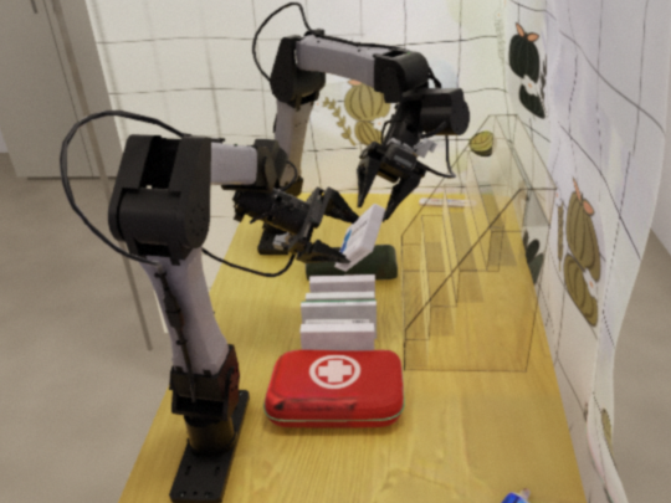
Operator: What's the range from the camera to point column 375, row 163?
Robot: roughly 37.5 inches
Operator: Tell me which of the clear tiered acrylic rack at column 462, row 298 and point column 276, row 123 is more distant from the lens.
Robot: point column 276, row 123
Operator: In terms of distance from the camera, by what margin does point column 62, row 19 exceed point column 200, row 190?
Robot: roughly 37.2 inches
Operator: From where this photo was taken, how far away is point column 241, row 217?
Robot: roughly 37.3 inches
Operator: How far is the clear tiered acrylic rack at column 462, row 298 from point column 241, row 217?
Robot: roughly 14.4 inches
